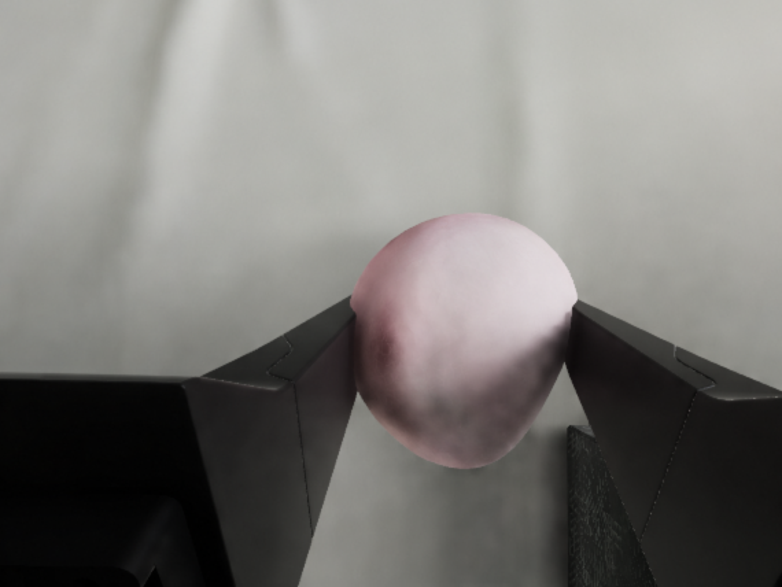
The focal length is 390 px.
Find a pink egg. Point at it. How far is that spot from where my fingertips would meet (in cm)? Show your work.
Where the fingertips would meet: at (461, 312), depth ≈ 11.4 cm
Pink egg: at (436, 336), depth ≈ 8.2 cm
Forward = object depth − fingertip depth = 8.2 − 11.4 = -3.2 cm
Right of the fingertips ≈ -0.7 cm
Down from the fingertips ≈ 0.1 cm
Straight-line distance = √(forward² + right² + down²) = √((-3.2)² + (-0.7)² + 0.1²) = 3.3 cm
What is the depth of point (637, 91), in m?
0.185
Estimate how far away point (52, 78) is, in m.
0.191
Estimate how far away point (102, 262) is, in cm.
17.0
